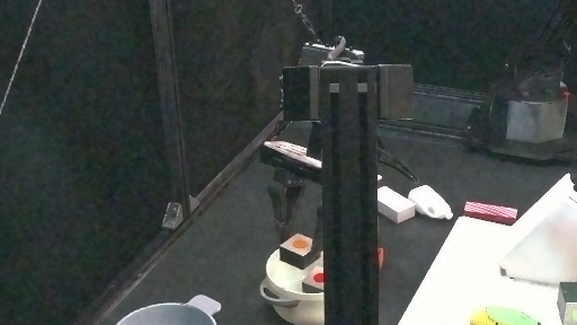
Camera-to-knife block at (x=570, y=222) range? (in m)
The knife block at (x=570, y=222) sits about 0.990m away.

Estimate how far from the lens the toy bowl at (x=196, y=322) is. (in m)
Roughly 0.962m.

what depth is pixel (x=143, y=227) at
(in m)
Depth: 1.128m.

need distance the toy bowl at (x=196, y=322) to pixel (x=118, y=229)
(in m)
approx 0.186m

Depth-wise, which is further back, pixel (x=251, y=60) or pixel (x=92, y=8)?
Pixel (x=251, y=60) sits farther back.

Determine whether pixel (x=301, y=14) or pixel (x=111, y=89) is closer to the camera.
Pixel (x=111, y=89) is nearer the lens.

What's the distance from my viewpoint to pixel (x=109, y=22)? (in m)
0.975m from the camera.

depth from camera for pixel (x=118, y=229)
(in m)
I'd estimate 1.070m.

